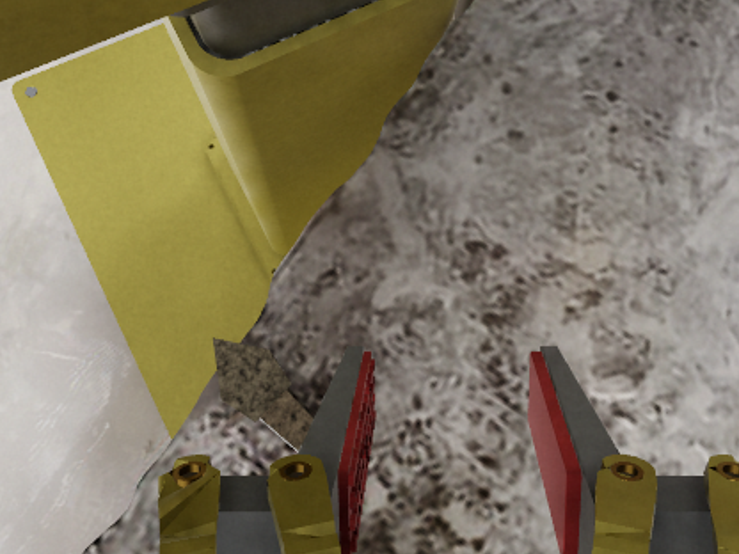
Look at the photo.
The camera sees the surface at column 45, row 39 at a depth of 20.9 cm.
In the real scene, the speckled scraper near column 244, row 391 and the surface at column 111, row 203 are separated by 56.0 cm, point to point.
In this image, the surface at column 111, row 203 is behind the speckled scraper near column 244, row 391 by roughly 49.2 cm.
